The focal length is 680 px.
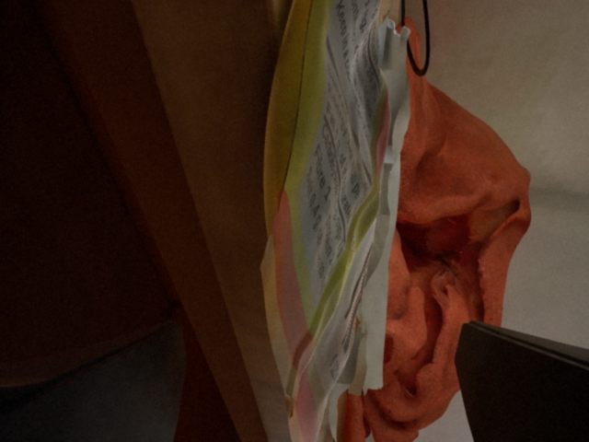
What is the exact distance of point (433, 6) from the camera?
0.734 meters

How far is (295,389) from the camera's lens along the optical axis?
0.422 feet

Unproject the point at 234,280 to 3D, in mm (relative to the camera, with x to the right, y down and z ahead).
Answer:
(-16, 16, 180)

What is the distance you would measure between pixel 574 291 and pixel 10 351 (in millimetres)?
702

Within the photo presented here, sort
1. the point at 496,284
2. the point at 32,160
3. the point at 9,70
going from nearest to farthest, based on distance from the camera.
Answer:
the point at 9,70, the point at 32,160, the point at 496,284

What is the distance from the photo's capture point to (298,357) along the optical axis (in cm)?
12.5

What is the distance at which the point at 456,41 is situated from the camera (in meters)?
0.769

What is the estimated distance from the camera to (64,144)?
0.490 metres

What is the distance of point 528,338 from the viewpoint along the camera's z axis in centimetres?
10.2

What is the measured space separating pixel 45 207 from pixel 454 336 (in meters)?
0.349

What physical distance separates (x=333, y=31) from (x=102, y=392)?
7.1 centimetres

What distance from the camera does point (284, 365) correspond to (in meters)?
0.115

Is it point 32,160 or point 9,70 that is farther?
point 32,160

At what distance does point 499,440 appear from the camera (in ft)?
0.358

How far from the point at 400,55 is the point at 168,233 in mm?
144

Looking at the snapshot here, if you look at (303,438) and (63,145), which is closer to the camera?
(303,438)

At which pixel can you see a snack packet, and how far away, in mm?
(335, 110), 109 mm

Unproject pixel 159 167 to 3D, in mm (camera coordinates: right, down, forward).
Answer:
(-49, -20, 249)
